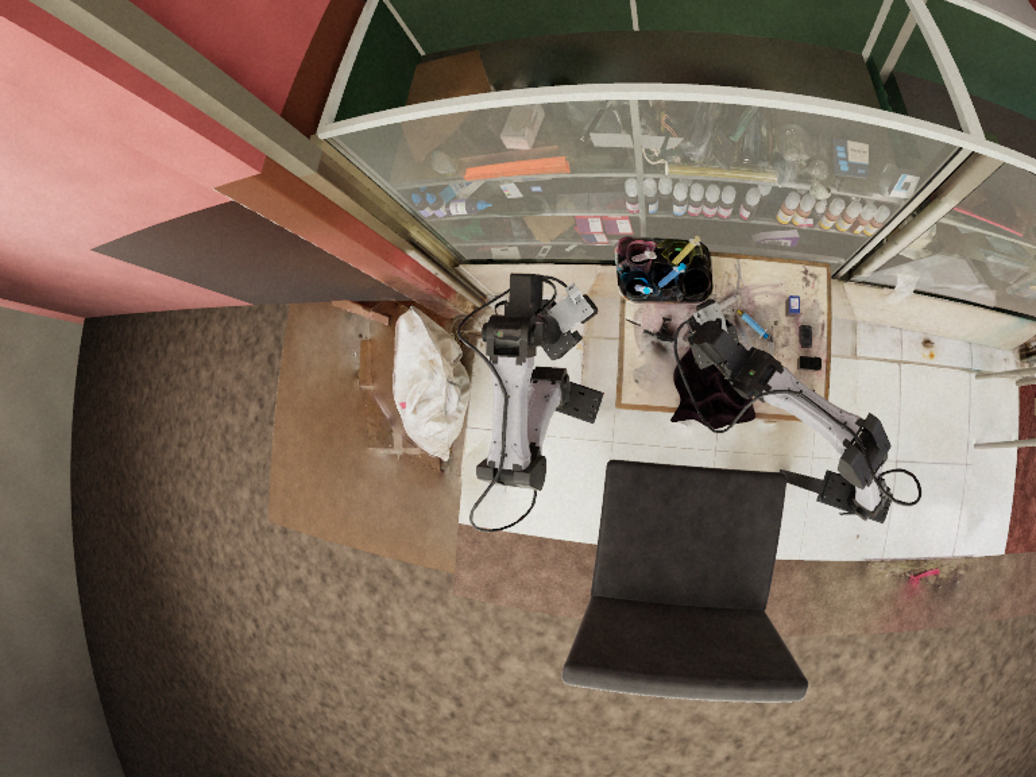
Prompt: Measure the width of the white sack seen at (x=436, y=389) from the image. Report lengths in cm. Number only.
Response: 30

Prompt: Say the depth of the white sack seen at (x=436, y=389). Report lengths in cm. Number only.
Response: 166

